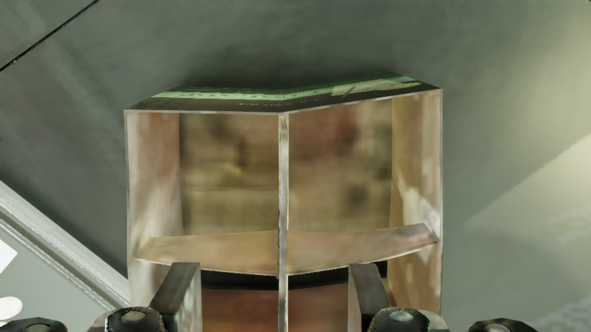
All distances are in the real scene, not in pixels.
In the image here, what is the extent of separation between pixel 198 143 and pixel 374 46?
4.03 inches

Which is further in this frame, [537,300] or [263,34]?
[537,300]

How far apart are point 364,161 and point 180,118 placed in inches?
3.81

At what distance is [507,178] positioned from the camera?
1.152 feet

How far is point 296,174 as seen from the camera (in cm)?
34.9

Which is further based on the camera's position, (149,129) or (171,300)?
(149,129)

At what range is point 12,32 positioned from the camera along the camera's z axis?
33.8 cm

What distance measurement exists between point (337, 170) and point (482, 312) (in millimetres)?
112

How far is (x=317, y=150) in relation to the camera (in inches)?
13.65

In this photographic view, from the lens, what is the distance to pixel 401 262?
31.3cm

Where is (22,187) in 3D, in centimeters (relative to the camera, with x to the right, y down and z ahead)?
(-14.3, 1.1, 35.3)

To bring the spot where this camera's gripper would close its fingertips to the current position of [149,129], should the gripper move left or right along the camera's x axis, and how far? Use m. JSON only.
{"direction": "left", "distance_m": 0.053}

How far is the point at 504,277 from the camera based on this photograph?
36.1cm

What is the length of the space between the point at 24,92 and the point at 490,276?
0.860 feet

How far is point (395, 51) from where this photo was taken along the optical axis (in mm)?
339

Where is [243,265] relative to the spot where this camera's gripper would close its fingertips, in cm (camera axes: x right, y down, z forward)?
(-1.3, 0.0, 5.5)

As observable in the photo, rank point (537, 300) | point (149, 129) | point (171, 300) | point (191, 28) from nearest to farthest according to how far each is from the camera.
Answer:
point (171, 300) → point (149, 129) → point (191, 28) → point (537, 300)

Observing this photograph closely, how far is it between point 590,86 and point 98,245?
269 millimetres

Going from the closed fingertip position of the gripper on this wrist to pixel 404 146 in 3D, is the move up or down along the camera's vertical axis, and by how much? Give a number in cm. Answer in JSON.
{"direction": "up", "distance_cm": 4.5}

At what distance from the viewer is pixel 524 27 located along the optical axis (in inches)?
13.24

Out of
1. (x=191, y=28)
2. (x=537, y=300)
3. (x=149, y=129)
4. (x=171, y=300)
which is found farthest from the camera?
(x=537, y=300)

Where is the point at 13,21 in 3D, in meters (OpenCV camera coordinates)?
(-0.141, -0.072, 0.337)

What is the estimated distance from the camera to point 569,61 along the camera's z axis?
13.37 inches

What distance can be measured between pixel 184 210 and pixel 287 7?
11.8 cm

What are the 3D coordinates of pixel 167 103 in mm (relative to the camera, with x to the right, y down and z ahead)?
(-48, -23, 252)

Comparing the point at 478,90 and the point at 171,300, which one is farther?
the point at 478,90

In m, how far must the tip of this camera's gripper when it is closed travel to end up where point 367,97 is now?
0.08
